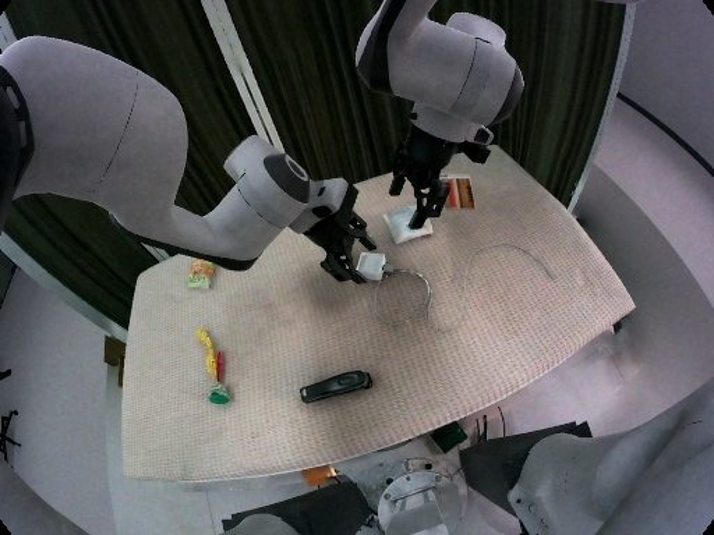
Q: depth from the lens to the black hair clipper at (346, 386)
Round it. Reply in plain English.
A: The black hair clipper at (346, 386) sits about 48 centimeters away.
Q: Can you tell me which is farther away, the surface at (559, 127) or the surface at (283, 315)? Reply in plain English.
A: The surface at (559, 127) is the farther one.
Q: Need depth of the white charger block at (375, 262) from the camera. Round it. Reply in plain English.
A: The camera is 61 centimeters from the white charger block at (375, 262).
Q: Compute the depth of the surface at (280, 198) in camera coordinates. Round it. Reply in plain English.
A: Close to 36 centimeters.
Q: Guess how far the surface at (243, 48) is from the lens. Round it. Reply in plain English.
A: Looks like 52 centimeters.
